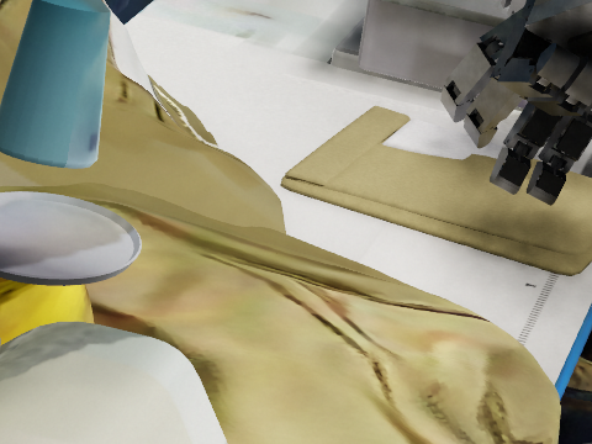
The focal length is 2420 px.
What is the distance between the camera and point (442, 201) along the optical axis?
201.2 cm

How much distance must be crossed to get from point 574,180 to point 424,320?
375mm

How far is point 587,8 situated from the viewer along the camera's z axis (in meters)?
1.77

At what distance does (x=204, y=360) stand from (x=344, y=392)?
97mm

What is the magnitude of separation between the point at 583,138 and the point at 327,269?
27.2cm

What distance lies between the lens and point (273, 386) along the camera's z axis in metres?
1.60

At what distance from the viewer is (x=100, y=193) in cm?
184.6

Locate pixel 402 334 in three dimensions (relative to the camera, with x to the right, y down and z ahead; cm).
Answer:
(7.6, 8.0, 172.4)

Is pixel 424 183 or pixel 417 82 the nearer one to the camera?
pixel 424 183

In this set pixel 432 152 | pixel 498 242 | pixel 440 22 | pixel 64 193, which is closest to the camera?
pixel 64 193

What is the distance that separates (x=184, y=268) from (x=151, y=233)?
0.195 feet

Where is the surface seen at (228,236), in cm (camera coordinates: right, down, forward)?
(-5.1, 1.1, 182.4)

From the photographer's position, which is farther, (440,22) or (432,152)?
(440,22)

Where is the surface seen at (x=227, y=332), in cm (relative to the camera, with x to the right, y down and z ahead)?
(-4.7, 7.5, 165.1)

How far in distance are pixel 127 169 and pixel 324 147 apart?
23.9cm

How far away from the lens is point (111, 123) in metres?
1.94

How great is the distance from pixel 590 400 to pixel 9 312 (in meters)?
1.36

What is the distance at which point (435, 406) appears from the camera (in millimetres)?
1658

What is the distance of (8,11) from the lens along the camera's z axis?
193.0 cm

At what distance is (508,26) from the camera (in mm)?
2012

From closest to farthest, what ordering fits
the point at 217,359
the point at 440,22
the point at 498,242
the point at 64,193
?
the point at 217,359
the point at 64,193
the point at 498,242
the point at 440,22

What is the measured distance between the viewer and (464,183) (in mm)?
2048
